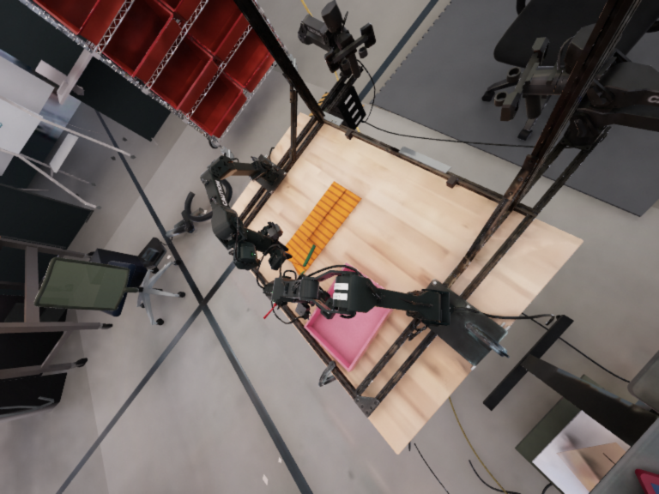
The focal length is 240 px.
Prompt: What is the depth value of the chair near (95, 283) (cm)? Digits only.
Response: 184.0

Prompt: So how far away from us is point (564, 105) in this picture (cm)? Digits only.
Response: 35.3

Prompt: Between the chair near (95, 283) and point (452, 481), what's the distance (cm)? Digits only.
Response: 266.2

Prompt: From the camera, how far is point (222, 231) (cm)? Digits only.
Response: 68.0

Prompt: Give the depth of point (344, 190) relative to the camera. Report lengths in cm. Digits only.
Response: 97.4

